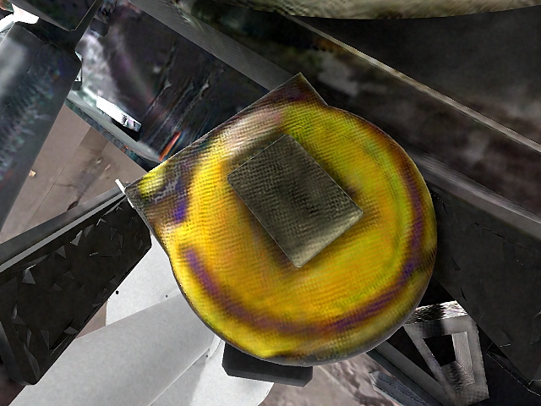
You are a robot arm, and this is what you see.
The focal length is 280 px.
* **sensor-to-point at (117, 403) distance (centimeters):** 38.1
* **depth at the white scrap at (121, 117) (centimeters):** 14.8
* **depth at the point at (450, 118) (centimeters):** 8.4
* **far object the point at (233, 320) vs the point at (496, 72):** point at (496, 72)
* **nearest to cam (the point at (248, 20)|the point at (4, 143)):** point at (4, 143)
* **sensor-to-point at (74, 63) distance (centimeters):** 8.3
